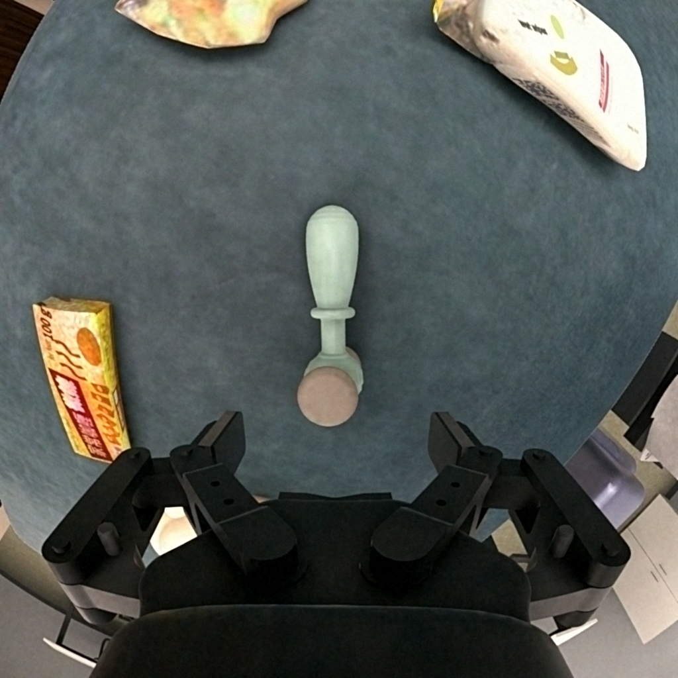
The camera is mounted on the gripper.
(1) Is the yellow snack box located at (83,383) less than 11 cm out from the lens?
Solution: no
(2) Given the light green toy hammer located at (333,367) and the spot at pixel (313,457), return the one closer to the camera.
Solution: the light green toy hammer located at (333,367)
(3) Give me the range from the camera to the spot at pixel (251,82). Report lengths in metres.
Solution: 0.165 m
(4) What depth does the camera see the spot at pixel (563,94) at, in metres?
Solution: 0.135 m
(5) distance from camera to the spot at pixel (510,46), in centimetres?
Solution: 12.3 cm
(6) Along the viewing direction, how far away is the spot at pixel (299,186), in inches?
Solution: 7.7 in
